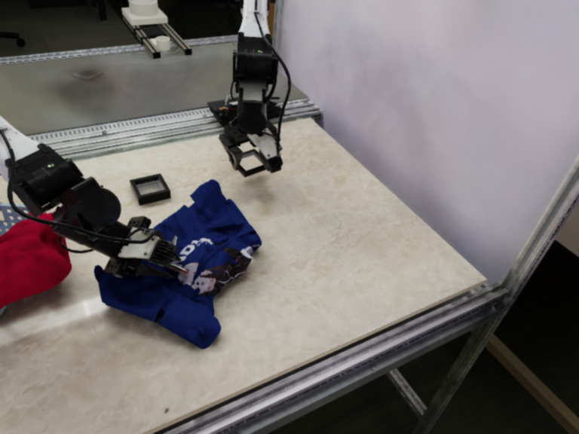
1. What is the distance between the camera and the point at (185, 188)? Use cm.
105.3 cm.
2. Looking at this photo, is the point at (313, 145) farther from the camera than the point at (390, 246)? Yes or no?
Yes.
3. What's the range from the camera to the point at (47, 285)? Use cm.
74.9 cm.
4. What depth would a depth sensor at the camera report for the point at (234, 138)? Use cm.
96.9 cm.
5. Next: the point at (343, 117) or the point at (472, 261), which is closer to the camera?
The point at (472, 261).
6. Next, the distance between the point at (472, 261) and the point at (234, 138). Use cm.
59.4 cm.
